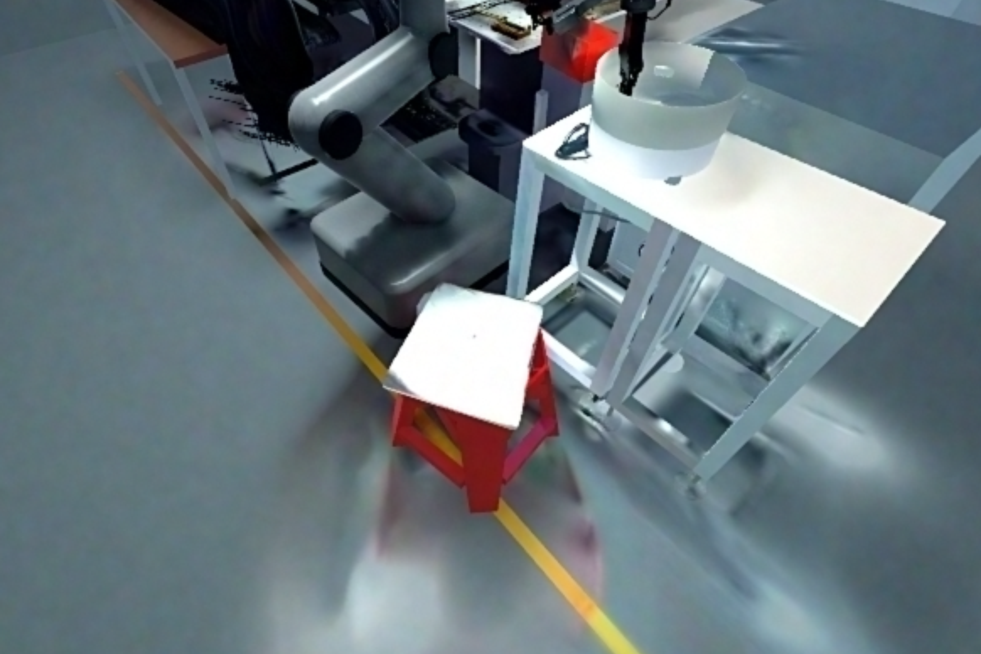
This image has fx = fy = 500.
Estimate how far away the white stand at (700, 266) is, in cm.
95.8
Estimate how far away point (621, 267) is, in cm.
173.8
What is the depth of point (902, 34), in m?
1.251
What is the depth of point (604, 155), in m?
1.001
